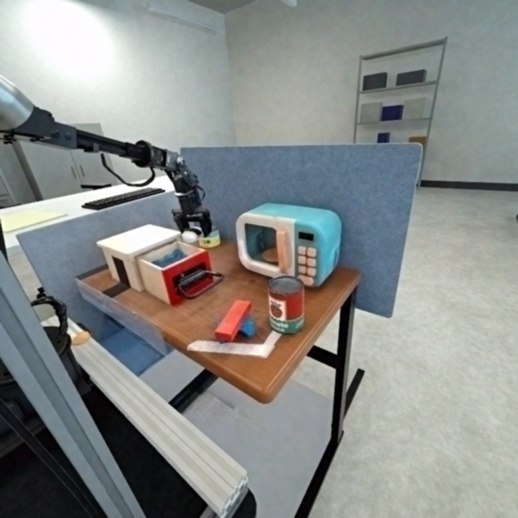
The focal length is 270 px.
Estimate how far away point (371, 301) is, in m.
0.65
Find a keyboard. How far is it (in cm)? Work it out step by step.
Position in the image: (122, 198)
Opposite edges: (84, 208), (161, 189)
Size in pixels = sqrt((161 - 84)**2 + (208 - 189)**2) = 79 px
Physical size ~ 35.9 cm
Depth = focal length * physical size / size in pixels = 270 * 35.9 / 79 = 122.7 cm
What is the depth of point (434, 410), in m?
0.98
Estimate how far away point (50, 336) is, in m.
0.38
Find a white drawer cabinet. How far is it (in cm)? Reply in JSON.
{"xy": [152, 238], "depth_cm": 63.9}
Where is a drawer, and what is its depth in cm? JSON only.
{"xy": [187, 274], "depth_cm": 55.9}
